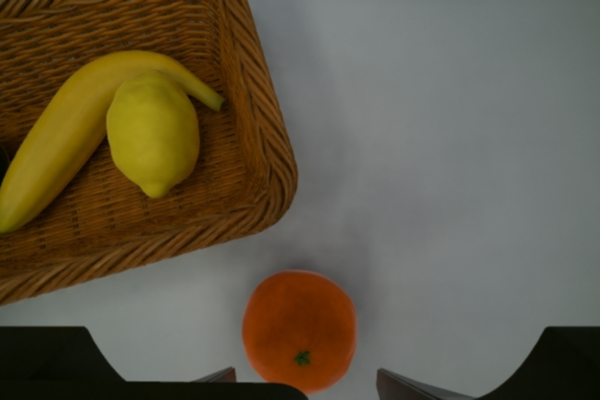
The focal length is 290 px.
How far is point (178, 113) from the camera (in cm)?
18.1
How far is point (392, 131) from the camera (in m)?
0.236
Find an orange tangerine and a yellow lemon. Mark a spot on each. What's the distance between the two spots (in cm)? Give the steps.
Orange tangerine: at (300, 350), depth ≈ 15.5 cm
Yellow lemon: at (146, 126), depth ≈ 17.0 cm
Offset in the image plane ≈ 15.3 cm
Depth offset = 17.0 - 15.5 = 1.5 cm
Total distance = √(offset in the image plane² + depth offset²) = √(15.3² + 1.5²) = 15.4 cm
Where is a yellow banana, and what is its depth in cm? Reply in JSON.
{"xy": [63, 125], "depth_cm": 20.2}
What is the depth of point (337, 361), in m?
0.160
